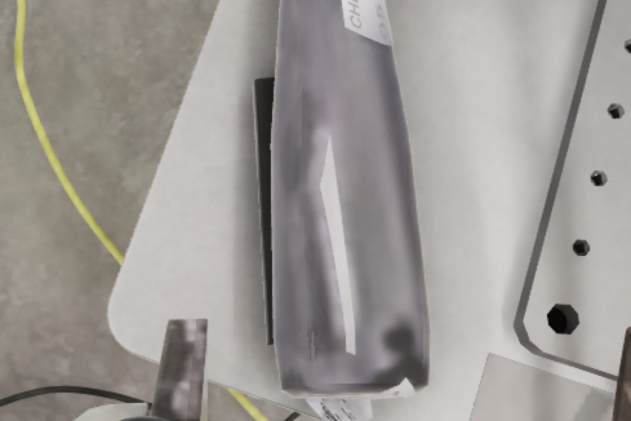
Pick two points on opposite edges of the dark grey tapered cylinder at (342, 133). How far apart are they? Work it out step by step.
True size ≈ 5.3 cm
Edges: (255, 139), (409, 130)
Size in pixels = √((409 - 255)² + (139 - 130)²) = 154 px
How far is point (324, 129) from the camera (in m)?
0.286
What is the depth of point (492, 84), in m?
0.334
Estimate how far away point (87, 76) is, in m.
1.128
